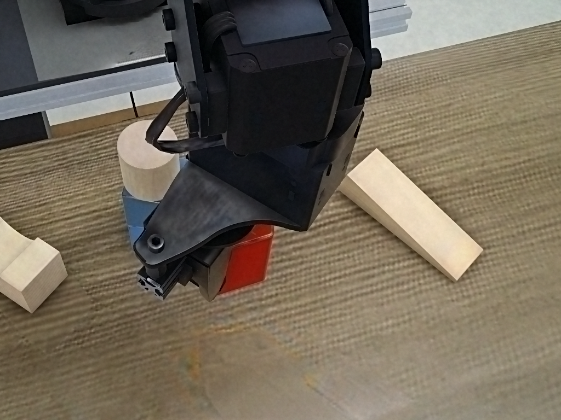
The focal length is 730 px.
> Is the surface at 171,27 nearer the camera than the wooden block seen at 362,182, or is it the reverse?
the surface at 171,27
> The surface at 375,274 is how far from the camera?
~426 millimetres
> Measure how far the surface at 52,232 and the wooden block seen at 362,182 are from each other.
~184 millimetres
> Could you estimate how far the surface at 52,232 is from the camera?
~423 millimetres
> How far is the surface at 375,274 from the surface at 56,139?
~214 millimetres
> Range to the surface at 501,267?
~436 millimetres
